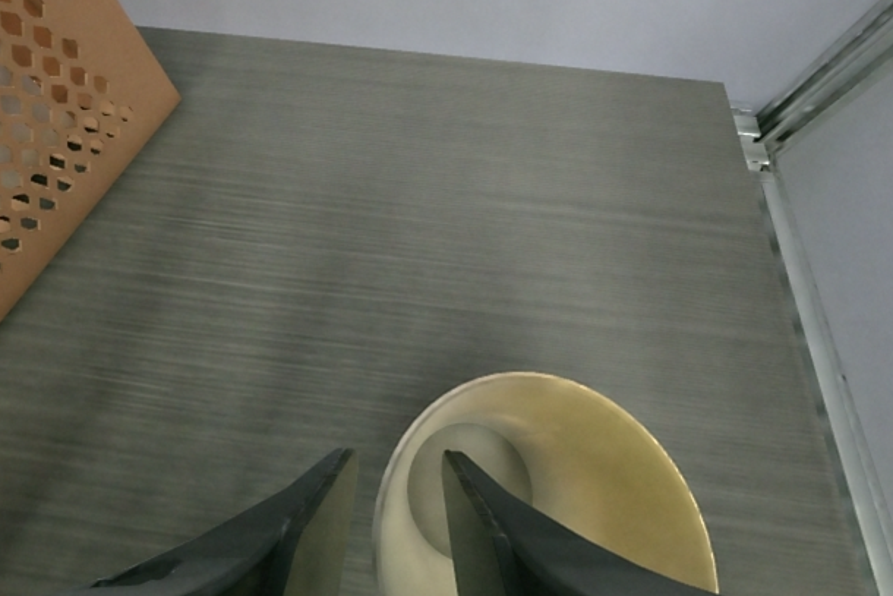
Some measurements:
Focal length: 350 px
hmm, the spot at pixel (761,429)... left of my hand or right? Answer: right
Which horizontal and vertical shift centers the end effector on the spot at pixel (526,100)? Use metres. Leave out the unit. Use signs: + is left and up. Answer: (-0.099, 0.084)
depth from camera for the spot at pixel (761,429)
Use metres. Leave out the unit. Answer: 0.191
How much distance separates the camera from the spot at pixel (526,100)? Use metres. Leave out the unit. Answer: 0.283
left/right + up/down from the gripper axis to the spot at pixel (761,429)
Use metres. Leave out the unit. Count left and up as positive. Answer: (-0.195, -0.065)
